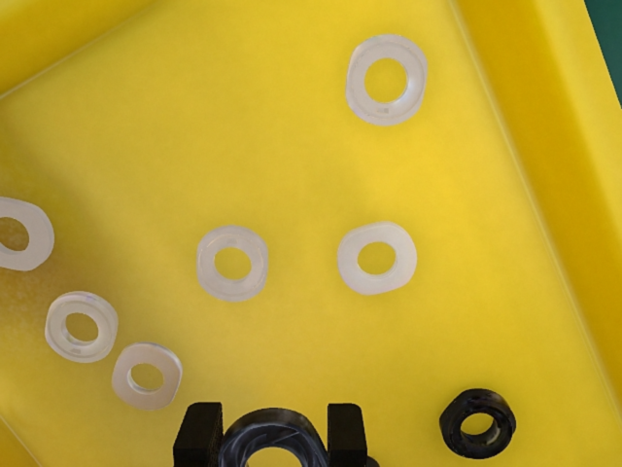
how much further forward from the fingertips to the white washer @ <400, 248>
Answer: ~2.4 inches
Find the left/right offset of the white washer @ <400, 248> relative to the tips of the gripper.
Answer: 1.5 inches right
To line the tool tip up with the white washer @ <400, 248>, do you move up or down in the image?
Answer: Up
